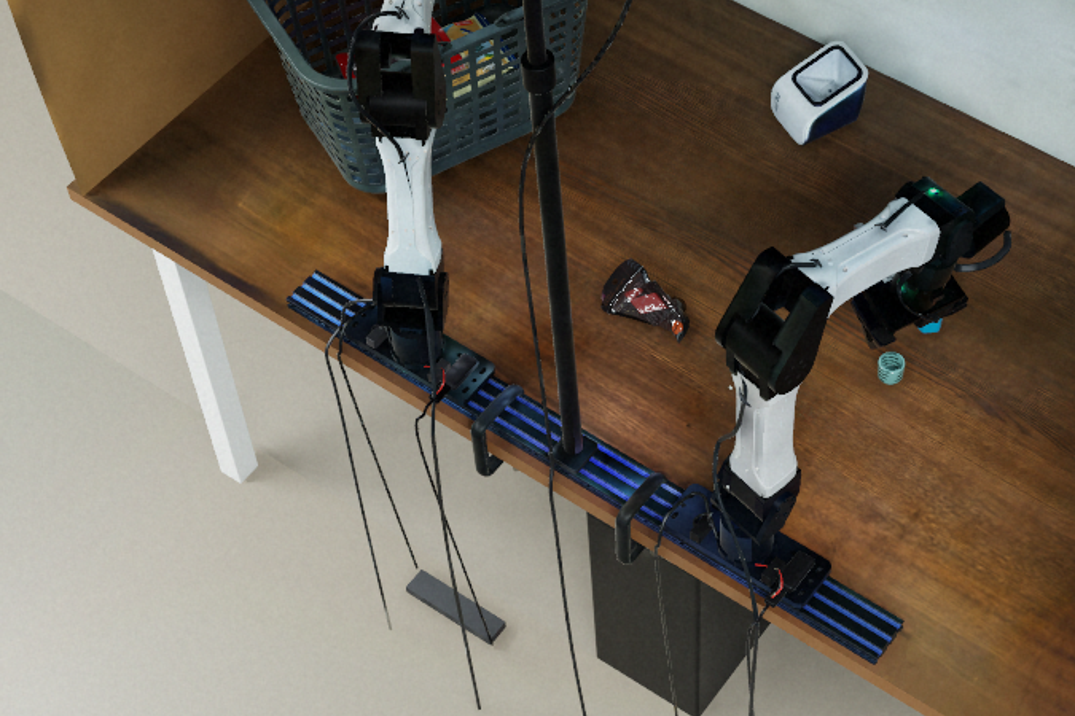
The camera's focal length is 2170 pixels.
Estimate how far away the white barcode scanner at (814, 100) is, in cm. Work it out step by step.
Physical span ≈ 13.9 cm
Edges: (781, 124), (864, 66)
Apparent span = sqrt((864 - 781)^2 + (124 - 66)^2) = 101 px
Distance = focal length * physical span / apparent span = 2170 * 13.9 / 101 = 298.6 cm
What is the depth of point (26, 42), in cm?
273.0
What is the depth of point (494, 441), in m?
2.69
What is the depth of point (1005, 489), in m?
2.62
